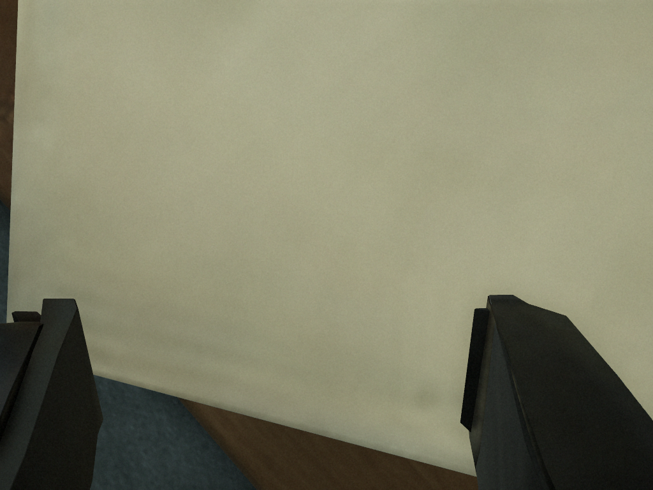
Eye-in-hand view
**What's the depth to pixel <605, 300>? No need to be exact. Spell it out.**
Six inches

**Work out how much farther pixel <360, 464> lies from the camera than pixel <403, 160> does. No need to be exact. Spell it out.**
Five inches

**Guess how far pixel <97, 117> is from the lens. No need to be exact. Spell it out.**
Six inches

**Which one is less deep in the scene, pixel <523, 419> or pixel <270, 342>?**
Pixel <523, 419>

